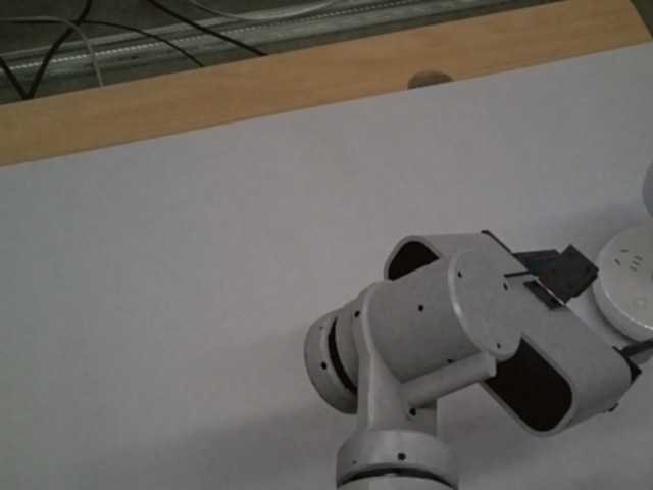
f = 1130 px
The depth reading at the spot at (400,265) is 75.9 cm.
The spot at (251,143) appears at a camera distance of 110.4 cm.
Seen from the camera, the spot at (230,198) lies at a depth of 106.6 cm.
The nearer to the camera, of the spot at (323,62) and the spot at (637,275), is the spot at (637,275).
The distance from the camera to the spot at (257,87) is 117.4 cm.
